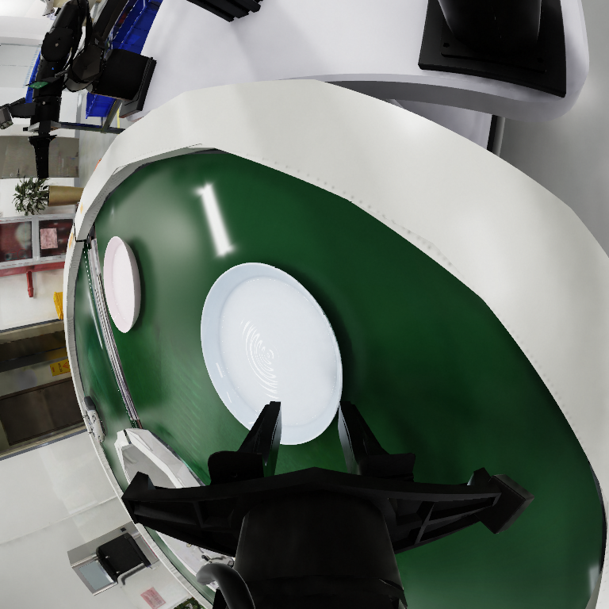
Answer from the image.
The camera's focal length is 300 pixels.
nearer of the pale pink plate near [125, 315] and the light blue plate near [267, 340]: The light blue plate.
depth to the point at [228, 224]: 30.0 centimetres.
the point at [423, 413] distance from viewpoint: 20.7 centimetres.
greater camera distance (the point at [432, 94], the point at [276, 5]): The point at [276, 5].
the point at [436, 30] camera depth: 14.3 centimetres.
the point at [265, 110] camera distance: 20.6 centimetres.
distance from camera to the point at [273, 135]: 20.5 centimetres.
